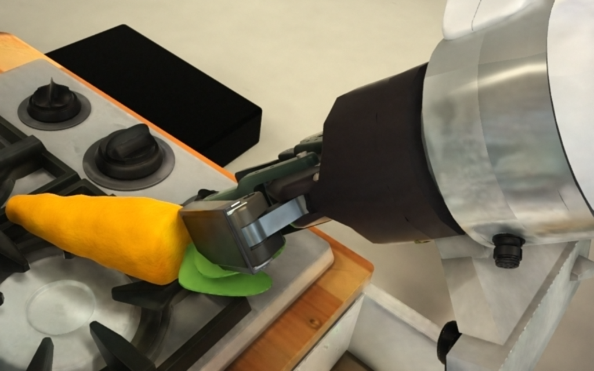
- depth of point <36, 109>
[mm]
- Roughly 417 mm
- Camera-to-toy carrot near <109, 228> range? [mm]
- Roughly 289 mm
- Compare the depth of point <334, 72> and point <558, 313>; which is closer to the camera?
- Point <558, 313>
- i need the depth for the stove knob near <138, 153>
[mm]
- Roughly 386 mm
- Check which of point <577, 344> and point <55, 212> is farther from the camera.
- Point <577, 344>
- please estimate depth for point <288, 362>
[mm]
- Roughly 322 mm
